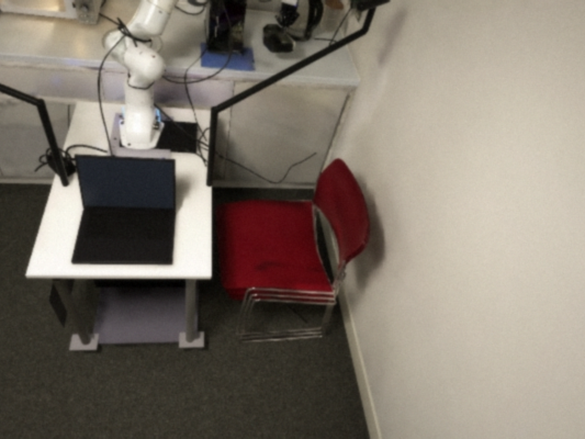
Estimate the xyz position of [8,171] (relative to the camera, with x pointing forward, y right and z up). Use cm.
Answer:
(234.6, -154.6, 26.0)

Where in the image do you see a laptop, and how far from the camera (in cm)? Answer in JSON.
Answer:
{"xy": [120, 193], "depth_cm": 156.6}

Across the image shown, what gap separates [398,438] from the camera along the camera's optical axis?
1.81m

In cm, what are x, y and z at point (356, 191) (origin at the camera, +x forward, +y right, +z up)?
(182.1, 26.3, 11.6)

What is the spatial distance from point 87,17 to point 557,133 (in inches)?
78.13

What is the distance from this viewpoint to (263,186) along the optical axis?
283.9cm

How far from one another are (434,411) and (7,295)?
1990mm

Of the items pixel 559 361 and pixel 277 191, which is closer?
pixel 559 361

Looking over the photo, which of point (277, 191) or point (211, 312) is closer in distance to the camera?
point (211, 312)

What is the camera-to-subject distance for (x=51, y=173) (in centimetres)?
240.4

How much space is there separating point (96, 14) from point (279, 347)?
1.83m

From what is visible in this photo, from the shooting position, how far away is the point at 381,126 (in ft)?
6.47

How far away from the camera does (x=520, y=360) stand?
1163 millimetres

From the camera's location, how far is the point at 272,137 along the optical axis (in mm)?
2431

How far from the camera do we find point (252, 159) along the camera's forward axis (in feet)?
8.35

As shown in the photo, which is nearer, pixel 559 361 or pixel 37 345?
pixel 559 361

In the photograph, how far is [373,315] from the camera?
204.6 centimetres

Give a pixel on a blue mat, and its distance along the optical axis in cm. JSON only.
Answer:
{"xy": [248, 58], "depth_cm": 212.7}

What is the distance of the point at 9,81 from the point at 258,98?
1.13 m
